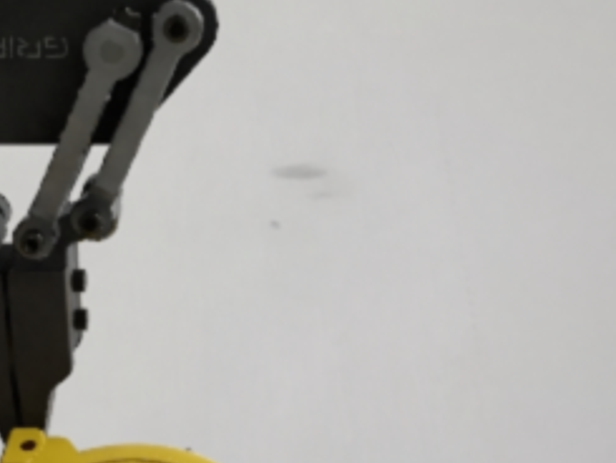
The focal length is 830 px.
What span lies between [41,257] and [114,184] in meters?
0.03

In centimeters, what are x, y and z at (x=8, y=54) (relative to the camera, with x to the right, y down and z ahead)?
(-5.9, -3.5, 16.0)

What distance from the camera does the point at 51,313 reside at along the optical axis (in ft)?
0.59

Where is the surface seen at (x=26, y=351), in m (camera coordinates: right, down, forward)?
(-0.064, 0.027, 0.184)

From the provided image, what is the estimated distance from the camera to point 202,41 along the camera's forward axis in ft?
0.54

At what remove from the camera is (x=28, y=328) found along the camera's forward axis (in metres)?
0.18

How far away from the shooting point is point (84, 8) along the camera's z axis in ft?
0.52

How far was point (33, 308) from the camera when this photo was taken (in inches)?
7.10

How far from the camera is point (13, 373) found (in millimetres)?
190

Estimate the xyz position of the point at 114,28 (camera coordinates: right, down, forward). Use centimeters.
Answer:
(-3.7, -3.8, 15.5)

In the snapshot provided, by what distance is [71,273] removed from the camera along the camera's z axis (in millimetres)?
188

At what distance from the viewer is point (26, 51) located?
16.0 cm

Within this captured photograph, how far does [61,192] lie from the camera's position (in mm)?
164
